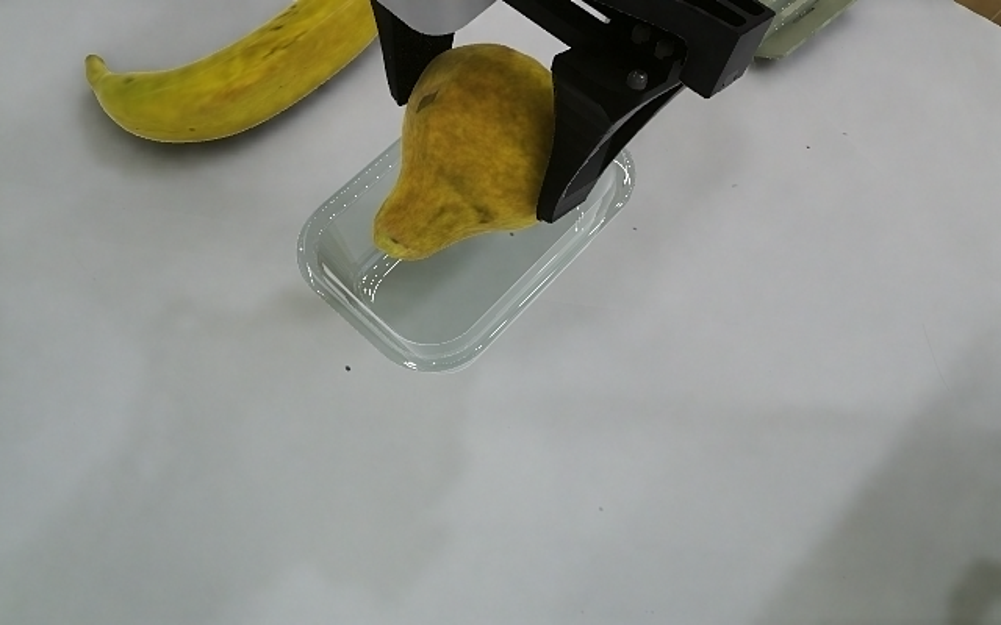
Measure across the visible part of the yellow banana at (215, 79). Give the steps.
Actual size: about 14.3 cm
Opposite edges: (104, 109), (372, 39)
Apparent size = sqrt((372 - 104)^2 + (109 - 39)^2) = 277 px
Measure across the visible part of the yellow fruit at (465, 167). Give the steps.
Actual size: about 7.3 cm
Opposite edges: (452, 243), (487, 44)
Apparent size = sqrt((487 - 452)^2 + (243 - 44)^2) = 202 px
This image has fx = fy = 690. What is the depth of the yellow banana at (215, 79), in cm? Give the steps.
Depth = focal length * actual size / apparent size = 690 * 14.3 / 277 = 35.6 cm
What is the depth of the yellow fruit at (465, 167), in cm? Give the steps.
Depth = focal length * actual size / apparent size = 690 * 7.3 / 202 = 24.9 cm
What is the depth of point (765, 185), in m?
0.353
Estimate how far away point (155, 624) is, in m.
0.280
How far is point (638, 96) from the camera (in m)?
0.181
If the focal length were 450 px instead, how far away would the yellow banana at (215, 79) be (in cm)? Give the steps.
Depth = focal length * actual size / apparent size = 450 * 14.3 / 277 = 23.2 cm
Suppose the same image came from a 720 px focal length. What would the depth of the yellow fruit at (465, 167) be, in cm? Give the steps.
Depth = focal length * actual size / apparent size = 720 * 7.3 / 202 = 26.0 cm
